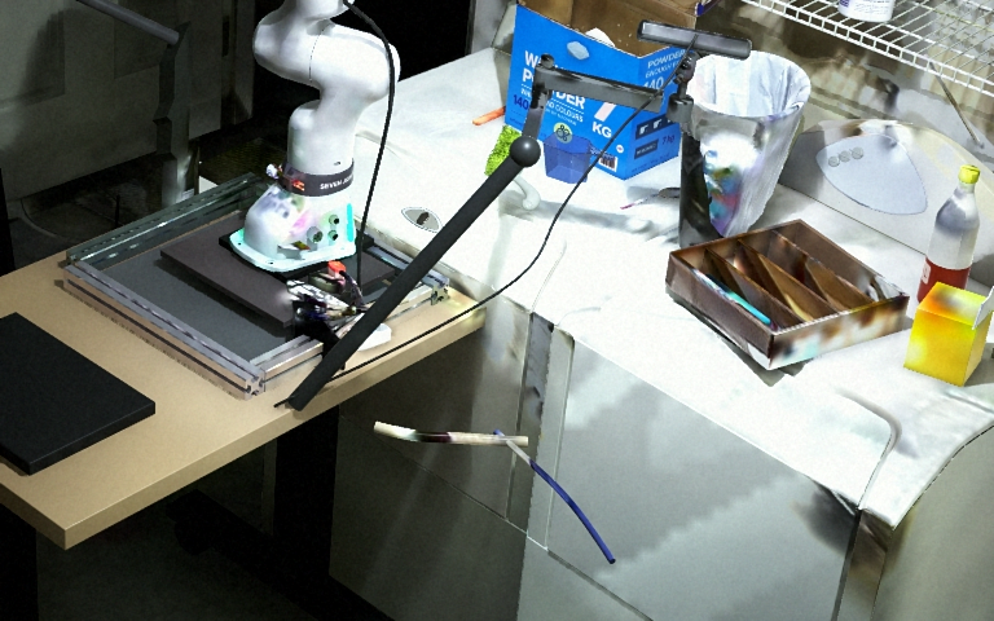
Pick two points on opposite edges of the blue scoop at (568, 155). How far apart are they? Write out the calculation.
Real size ≈ 8.7 cm
Opposite edges: (560, 181), (575, 135)
Apparent size = sqrt((575 - 560)^2 + (181 - 135)^2) = 48 px
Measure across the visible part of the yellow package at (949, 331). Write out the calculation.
Real size ≈ 14.3 cm
Opposite edges: (937, 378), (960, 290)
Apparent size = sqrt((960 - 937)^2 + (378 - 290)^2) = 91 px
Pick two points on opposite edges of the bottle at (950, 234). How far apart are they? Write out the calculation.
Real size ≈ 7.3 cm
Opposite edges: (932, 230), (976, 241)
Apparent size = sqrt((976 - 932)^2 + (241 - 230)^2) = 45 px
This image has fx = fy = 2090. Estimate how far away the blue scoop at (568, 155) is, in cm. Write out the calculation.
Depth = focal length * real size / apparent size = 2090 * 8.7 / 48 = 378.8 cm
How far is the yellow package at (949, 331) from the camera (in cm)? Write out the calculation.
Depth = focal length * real size / apparent size = 2090 * 14.3 / 91 = 328.4 cm
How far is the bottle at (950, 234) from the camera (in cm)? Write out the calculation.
Depth = focal length * real size / apparent size = 2090 * 7.3 / 45 = 339.0 cm
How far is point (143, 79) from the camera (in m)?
5.003
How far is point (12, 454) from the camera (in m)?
3.032
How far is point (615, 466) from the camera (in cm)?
343.1
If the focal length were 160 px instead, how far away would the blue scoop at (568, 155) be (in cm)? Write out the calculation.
Depth = focal length * real size / apparent size = 160 * 8.7 / 48 = 29.0 cm
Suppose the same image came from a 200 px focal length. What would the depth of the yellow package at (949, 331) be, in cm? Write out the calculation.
Depth = focal length * real size / apparent size = 200 * 14.3 / 91 = 31.4 cm
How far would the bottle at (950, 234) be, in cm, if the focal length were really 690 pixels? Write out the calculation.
Depth = focal length * real size / apparent size = 690 * 7.3 / 45 = 111.9 cm
